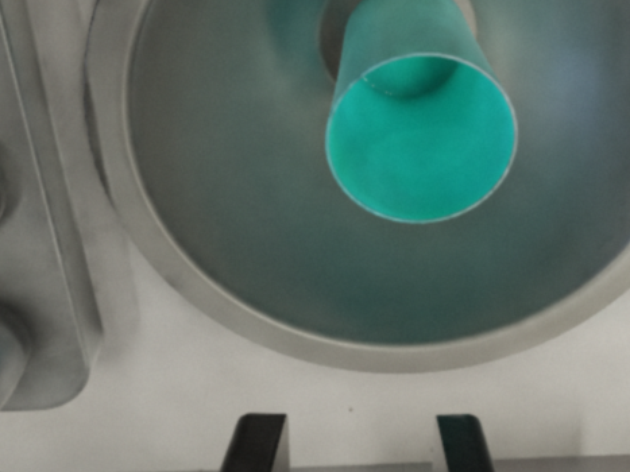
| the teal cup located at <433, 105>–pixel <524, 74> distance | 3.0 cm |
| pixel <424, 150> depth value | 28.9 cm |
| the teal cup located at <433, 105> depth (from camera) | 30.6 cm |
| farther target (pixel <194, 162>, pixel <53, 61>) | pixel <194, 162> |
| distance camera to pixel <524, 74> | 30.5 cm |
| distance camera to pixel <46, 335> | 27.6 cm |
